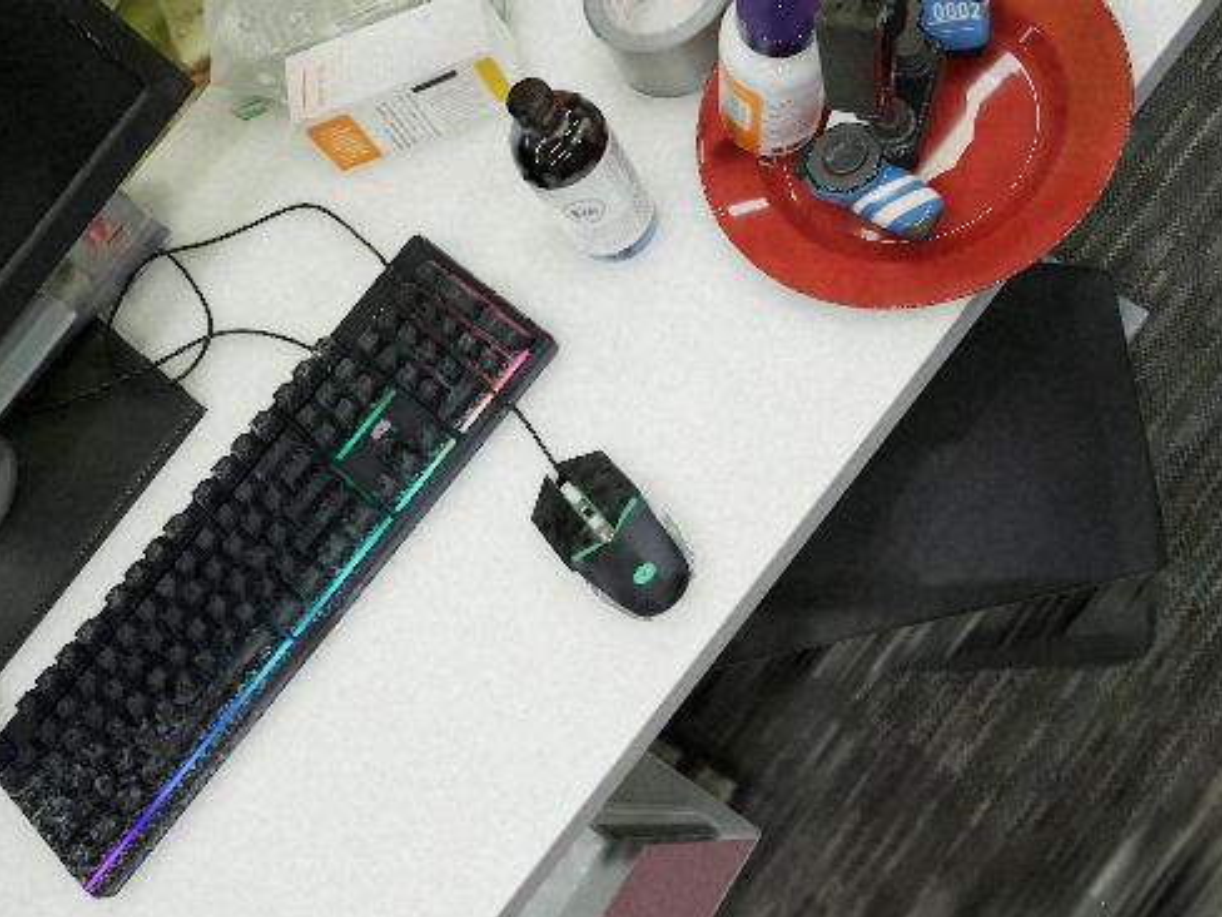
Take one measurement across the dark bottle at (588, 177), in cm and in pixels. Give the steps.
True size ≈ 5.6 cm
Endpoints: (548, 208), (625, 150)
Apparent size = √((625 − 548)² + (208 − 150)²) = 96 px
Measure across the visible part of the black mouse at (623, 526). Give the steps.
True size ≈ 5.6 cm
Endpoints: (578, 572), (649, 501)
Apparent size = √((649 − 578)² + (572 − 501)²) = 100 px
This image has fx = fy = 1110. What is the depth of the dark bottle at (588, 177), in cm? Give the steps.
Distance from the camera = focal length × true size ÷ apparent size = 1110 × 5.6 ÷ 96 = 64.8 cm
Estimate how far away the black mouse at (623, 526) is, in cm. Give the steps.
Distance from the camera = focal length × true size ÷ apparent size = 1110 × 5.6 ÷ 100 = 62.2 cm
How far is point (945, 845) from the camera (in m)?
1.261
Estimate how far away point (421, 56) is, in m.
0.721
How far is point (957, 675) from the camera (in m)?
1.309
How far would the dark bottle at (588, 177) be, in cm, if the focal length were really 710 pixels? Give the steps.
Distance from the camera = focal length × true size ÷ apparent size = 710 × 5.6 ÷ 96 = 41.4 cm
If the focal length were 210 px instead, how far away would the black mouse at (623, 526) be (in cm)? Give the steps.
Distance from the camera = focal length × true size ÷ apparent size = 210 × 5.6 ÷ 100 = 11.8 cm
